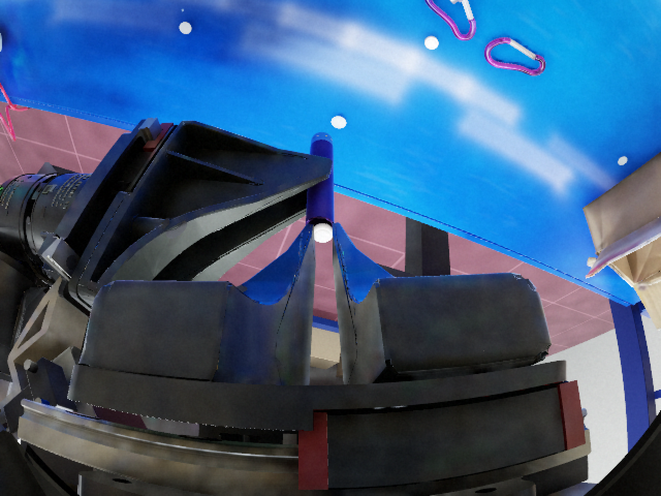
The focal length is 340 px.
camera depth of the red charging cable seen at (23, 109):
269 millimeters
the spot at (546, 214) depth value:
305 millimeters
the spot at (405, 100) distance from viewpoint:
234 millimeters
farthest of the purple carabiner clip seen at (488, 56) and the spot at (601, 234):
The spot at (601, 234)
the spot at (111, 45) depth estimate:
206 millimeters
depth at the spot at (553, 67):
181 millimeters
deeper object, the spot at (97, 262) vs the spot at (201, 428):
The spot at (97, 262)
